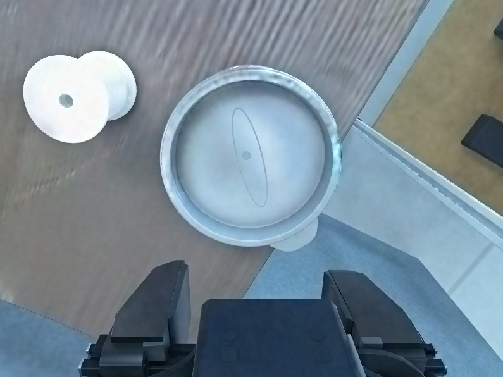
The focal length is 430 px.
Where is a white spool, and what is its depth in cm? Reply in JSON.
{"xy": [60, 111], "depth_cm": 15.7}
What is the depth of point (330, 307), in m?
0.088
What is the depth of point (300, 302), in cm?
8.9
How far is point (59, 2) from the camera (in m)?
0.186
